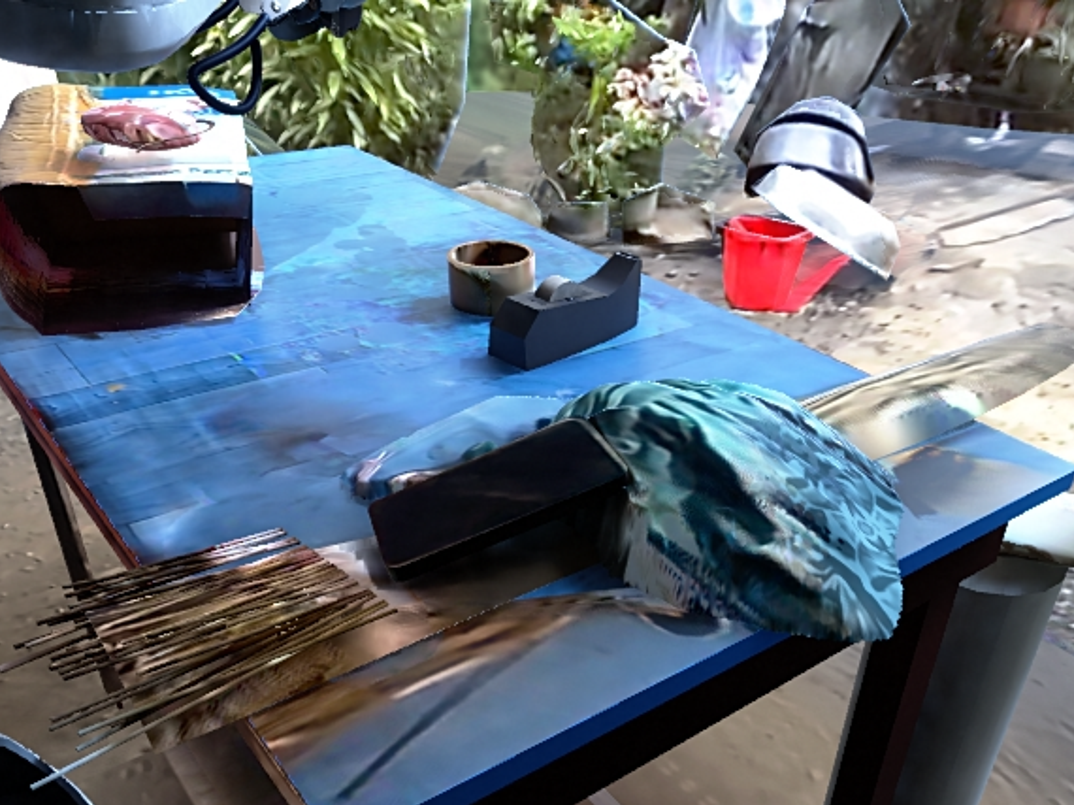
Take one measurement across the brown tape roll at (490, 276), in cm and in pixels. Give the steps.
Physical size ≈ 8.2 cm
Opposite edges: (448, 278), (535, 278)
Size in the image = 535 - 448 = 87 px
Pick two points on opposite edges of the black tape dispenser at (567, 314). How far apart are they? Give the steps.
Physical size ≈ 7.1 cm
Opposite edges: (553, 275), (581, 352)
Size in the image = sqrt((581 - 553)^2 + (352 - 275)^2) = 82 px
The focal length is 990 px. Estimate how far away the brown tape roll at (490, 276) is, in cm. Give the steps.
Distance = focal length * physical size / size in the image = 990 * 8.2 / 87 = 93.3 cm
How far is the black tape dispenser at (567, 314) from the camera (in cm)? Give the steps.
Distance = focal length * physical size / size in the image = 990 * 7.1 / 82 = 85.7 cm
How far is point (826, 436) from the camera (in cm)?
69.5
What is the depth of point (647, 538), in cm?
57.8
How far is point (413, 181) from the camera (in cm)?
134.8
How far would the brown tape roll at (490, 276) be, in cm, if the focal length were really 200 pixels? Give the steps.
Distance = focal length * physical size / size in the image = 200 * 8.2 / 87 = 18.9 cm
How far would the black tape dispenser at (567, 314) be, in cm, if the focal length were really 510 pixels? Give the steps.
Distance = focal length * physical size / size in the image = 510 * 7.1 / 82 = 44.2 cm
